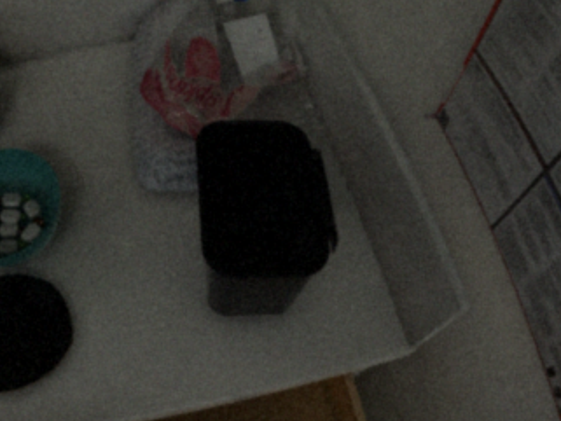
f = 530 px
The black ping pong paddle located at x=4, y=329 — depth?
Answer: Close to 22.5 inches.
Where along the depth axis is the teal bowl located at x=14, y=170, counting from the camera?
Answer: It's 26.2 inches away.
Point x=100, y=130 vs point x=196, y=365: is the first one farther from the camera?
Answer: Yes
